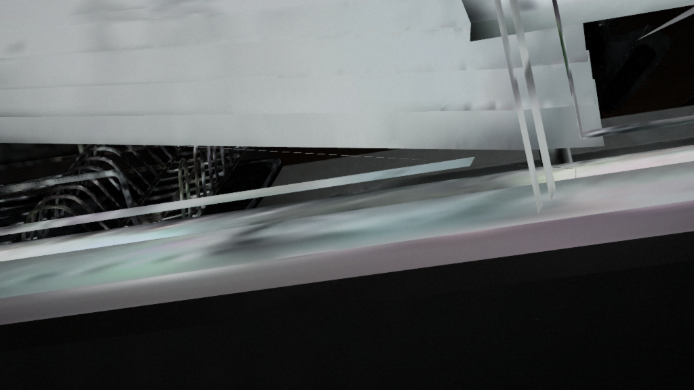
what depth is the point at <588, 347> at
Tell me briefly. Close to 192cm.
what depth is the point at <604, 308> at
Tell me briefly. Close to 190cm.
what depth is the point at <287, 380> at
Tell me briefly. Close to 198cm.
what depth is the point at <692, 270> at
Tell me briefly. Close to 188cm.
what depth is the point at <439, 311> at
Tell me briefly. Close to 193cm.
